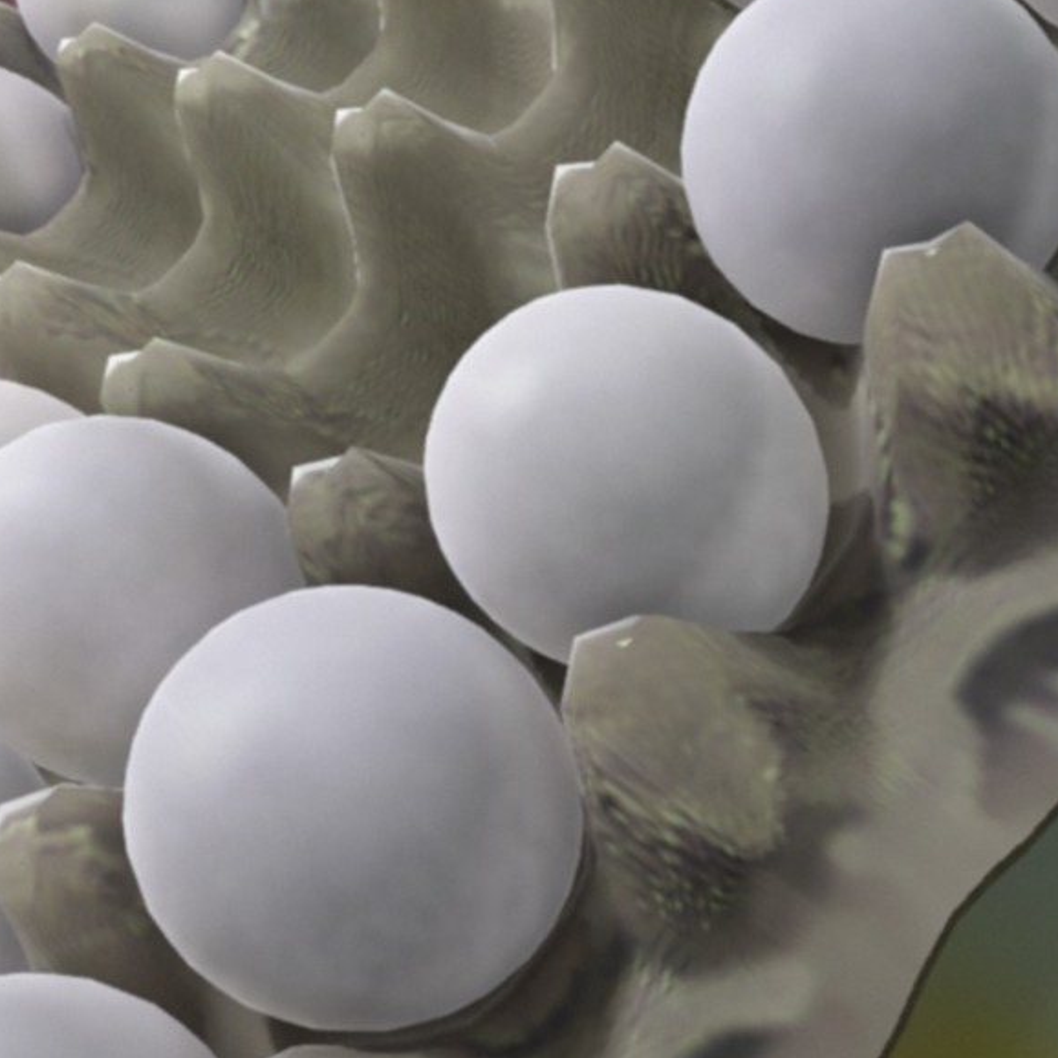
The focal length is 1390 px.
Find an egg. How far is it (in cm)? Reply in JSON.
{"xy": [290, 762], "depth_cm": 12.0}
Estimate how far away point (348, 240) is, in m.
0.230
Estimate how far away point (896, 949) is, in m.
0.117
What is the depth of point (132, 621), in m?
0.152
